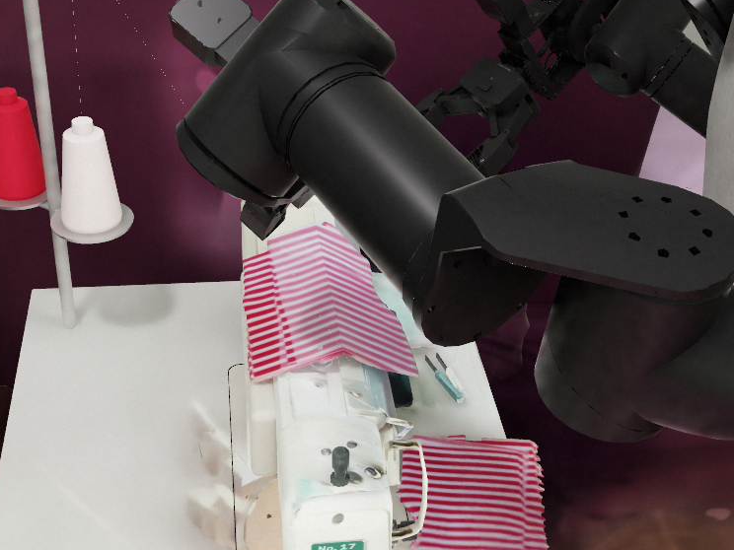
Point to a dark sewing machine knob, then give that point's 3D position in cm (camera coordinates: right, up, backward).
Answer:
(337, 465), at (-2.3, -15.1, -98.0)

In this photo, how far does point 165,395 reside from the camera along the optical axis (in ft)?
4.71

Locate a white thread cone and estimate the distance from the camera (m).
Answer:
[89,190], 1.367 m

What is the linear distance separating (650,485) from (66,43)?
3.872 feet

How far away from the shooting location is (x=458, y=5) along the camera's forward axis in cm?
189.7

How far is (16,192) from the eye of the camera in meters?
1.44

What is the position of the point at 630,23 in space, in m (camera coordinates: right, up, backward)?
(0.282, 0.270, -1.326)

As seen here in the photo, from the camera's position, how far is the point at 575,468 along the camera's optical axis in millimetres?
2020

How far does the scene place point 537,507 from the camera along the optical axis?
1296mm

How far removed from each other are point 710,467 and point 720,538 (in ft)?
0.60

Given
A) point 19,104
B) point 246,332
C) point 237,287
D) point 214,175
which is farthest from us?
point 237,287

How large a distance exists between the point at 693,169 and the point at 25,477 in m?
1.48

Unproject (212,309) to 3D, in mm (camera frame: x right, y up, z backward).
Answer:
(-197, -43, -1585)

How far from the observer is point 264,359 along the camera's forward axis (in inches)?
44.62

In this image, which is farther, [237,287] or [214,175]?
[237,287]

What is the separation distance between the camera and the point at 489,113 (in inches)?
54.43

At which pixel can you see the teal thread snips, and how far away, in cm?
(455,388), 144.6 cm

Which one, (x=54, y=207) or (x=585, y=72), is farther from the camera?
(x=585, y=72)

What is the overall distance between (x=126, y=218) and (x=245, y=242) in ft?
0.48

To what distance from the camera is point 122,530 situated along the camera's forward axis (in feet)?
4.12
